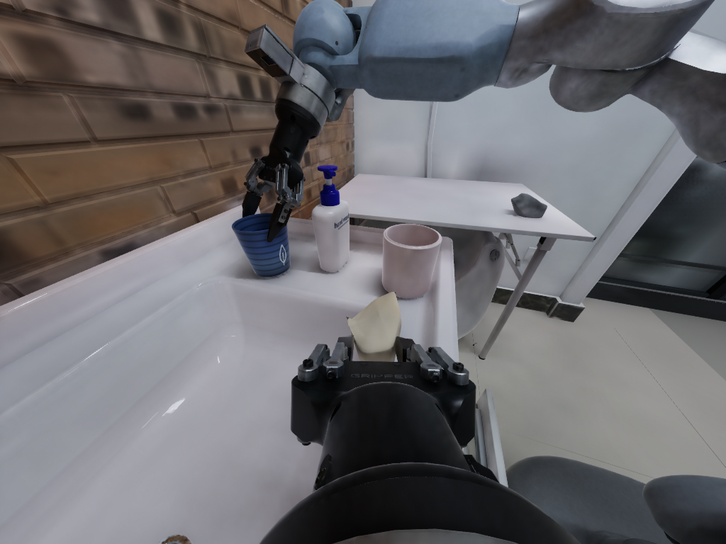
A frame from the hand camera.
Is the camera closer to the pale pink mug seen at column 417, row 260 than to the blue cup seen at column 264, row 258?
yes
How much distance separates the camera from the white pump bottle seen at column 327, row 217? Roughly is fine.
around 13 inches
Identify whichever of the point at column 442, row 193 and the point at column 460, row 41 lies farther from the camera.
the point at column 442, row 193
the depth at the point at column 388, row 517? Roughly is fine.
around 1 inch
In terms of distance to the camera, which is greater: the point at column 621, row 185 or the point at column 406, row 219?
the point at column 621, row 185
